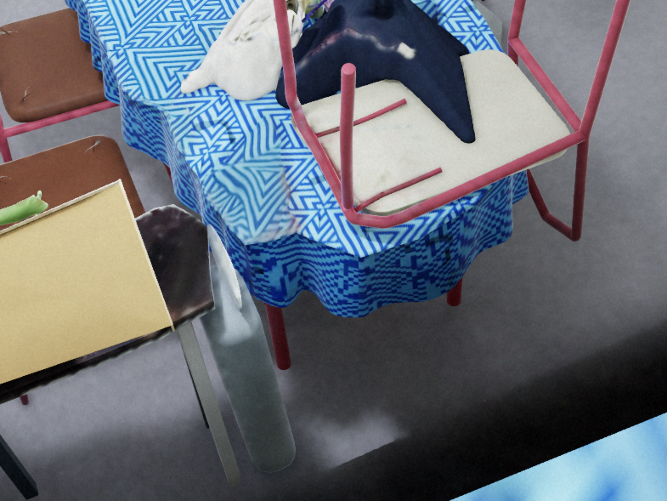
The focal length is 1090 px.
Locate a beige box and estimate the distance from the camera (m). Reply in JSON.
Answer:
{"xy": [79, 247], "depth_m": 1.975}

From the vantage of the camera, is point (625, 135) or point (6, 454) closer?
point (6, 454)

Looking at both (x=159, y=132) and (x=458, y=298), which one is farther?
(x=458, y=298)

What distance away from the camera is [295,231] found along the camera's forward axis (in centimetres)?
220.2

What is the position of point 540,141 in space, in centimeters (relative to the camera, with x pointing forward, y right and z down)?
(224.3, 42.7, -22.4)

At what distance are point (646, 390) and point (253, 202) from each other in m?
1.21

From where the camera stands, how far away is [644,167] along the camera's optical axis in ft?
10.62

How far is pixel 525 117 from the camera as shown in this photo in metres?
2.28

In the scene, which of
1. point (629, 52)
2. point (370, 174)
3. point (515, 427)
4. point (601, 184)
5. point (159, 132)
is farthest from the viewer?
point (629, 52)

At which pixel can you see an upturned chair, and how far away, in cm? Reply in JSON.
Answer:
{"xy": [400, 174], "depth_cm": 221.3}

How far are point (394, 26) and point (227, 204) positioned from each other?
536 millimetres

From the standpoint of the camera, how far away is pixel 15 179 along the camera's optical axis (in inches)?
105.89

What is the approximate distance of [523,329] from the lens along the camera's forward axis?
2.94m

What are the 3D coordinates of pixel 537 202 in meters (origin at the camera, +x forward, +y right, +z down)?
(2.725, 0.510, -0.121)

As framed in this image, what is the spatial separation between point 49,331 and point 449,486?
115.9 centimetres

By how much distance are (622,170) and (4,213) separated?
6.349 ft

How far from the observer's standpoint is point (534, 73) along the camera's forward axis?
2.34 m

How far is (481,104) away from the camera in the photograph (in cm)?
231.3

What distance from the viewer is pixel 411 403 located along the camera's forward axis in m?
2.83
